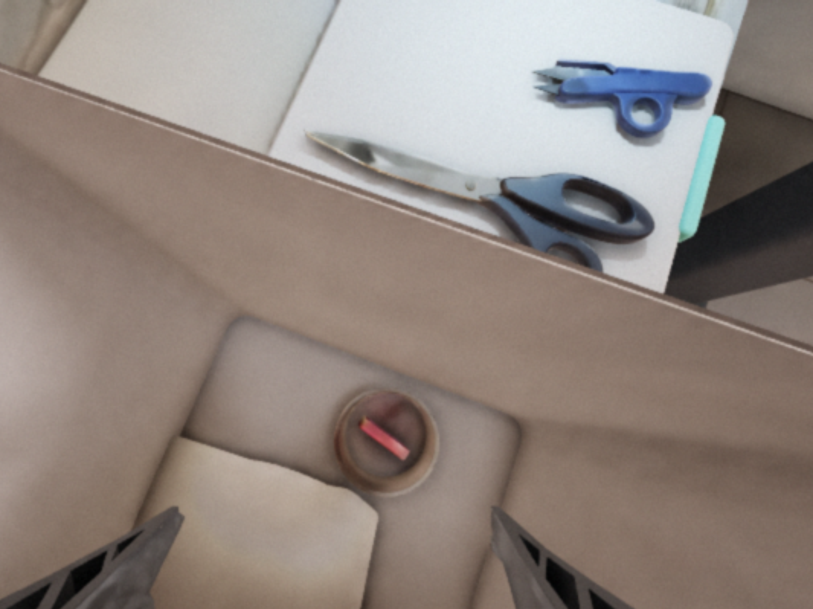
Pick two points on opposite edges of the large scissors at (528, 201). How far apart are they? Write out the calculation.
True span ≈ 22.4 cm
Endpoints: (328, 132), (640, 240)
Span in pixels = sqrt((640 - 328)^2 + (240 - 132)^2) = 330 px
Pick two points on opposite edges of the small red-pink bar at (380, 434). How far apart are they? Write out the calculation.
True span ≈ 3.6 cm
Endpoints: (360, 420), (407, 455)
Span in pixels = sqrt((407 - 360)^2 + (455 - 420)^2) = 59 px
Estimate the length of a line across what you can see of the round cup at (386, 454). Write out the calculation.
True span ≈ 6.2 cm
Endpoints: (386, 387), (386, 497)
Span in pixels = 497 - 387 = 110 px
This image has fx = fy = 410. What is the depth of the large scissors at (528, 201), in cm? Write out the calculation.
Depth = focal length * true span / span in pixels = 410 * 22.4 / 330 = 27.8 cm
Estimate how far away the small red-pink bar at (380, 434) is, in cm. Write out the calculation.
Depth = focal length * true span / span in pixels = 410 * 3.6 / 59 = 25.0 cm
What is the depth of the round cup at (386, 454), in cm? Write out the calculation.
Depth = focal length * true span / span in pixels = 410 * 6.2 / 110 = 23.1 cm
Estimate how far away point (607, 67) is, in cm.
29.4
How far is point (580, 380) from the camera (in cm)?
12.6
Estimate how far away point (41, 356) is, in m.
0.15
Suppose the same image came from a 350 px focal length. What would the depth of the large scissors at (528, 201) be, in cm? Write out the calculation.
Depth = focal length * true span / span in pixels = 350 * 22.4 / 330 = 23.8 cm
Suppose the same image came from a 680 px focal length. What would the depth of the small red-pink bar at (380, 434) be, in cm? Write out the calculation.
Depth = focal length * true span / span in pixels = 680 * 3.6 / 59 = 41.5 cm
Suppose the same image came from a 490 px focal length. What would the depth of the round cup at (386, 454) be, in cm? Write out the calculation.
Depth = focal length * true span / span in pixels = 490 * 6.2 / 110 = 27.6 cm
